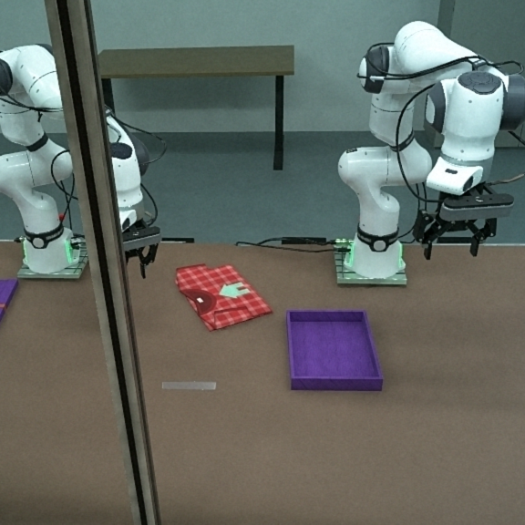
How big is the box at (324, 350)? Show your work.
Actual size ≈ 22.1 cm
Edges: (288, 350), (375, 350)
Size in the image = 375 - 288 = 87 px
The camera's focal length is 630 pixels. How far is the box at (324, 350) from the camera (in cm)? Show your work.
Depth = focal length * actual size / size in the image = 630 * 22.1 / 87 = 160.0 cm
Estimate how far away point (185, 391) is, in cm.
155.7
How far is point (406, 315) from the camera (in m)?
1.77
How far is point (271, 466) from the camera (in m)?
1.35
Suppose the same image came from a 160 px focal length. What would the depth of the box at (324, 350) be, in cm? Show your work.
Depth = focal length * actual size / size in the image = 160 * 22.1 / 87 = 40.6 cm
